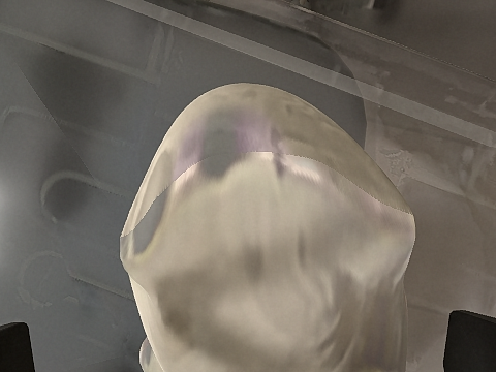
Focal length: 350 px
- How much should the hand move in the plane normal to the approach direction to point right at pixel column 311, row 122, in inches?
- Move the gripper 1.0 in right and 1.7 in up.
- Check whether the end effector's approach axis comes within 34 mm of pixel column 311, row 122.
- Nope
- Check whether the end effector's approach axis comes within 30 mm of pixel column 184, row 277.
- Yep
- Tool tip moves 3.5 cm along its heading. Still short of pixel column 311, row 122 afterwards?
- Yep
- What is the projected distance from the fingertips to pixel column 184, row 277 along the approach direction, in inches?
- Estimated 0.8 in.
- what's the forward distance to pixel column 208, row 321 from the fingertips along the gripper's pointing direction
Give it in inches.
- 0.6 in along the approach axis.
